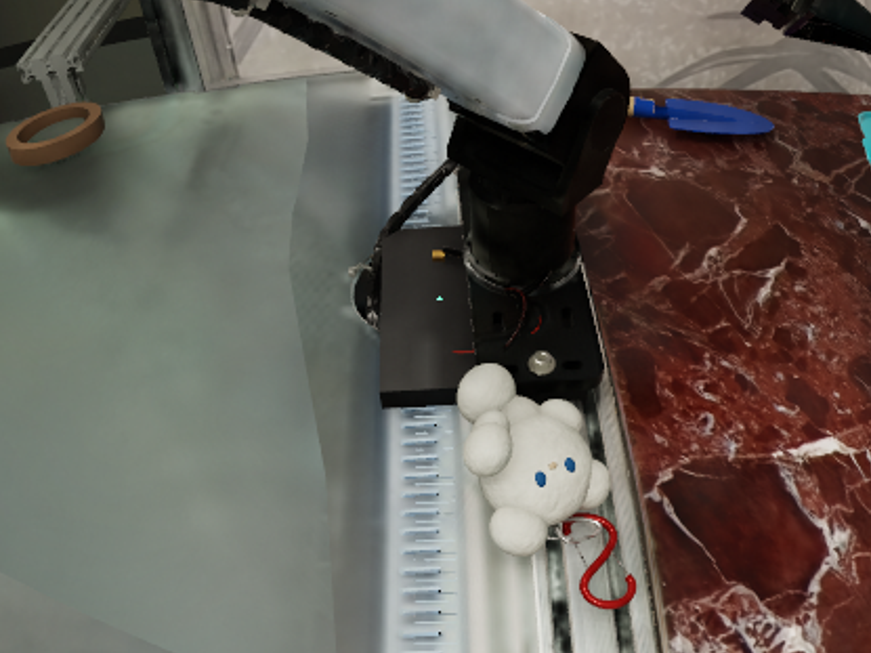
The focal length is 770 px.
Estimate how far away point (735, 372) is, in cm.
41.6
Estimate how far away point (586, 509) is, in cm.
36.4
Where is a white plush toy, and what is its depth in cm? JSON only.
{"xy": [515, 448], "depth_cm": 35.8}
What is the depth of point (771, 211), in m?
0.504
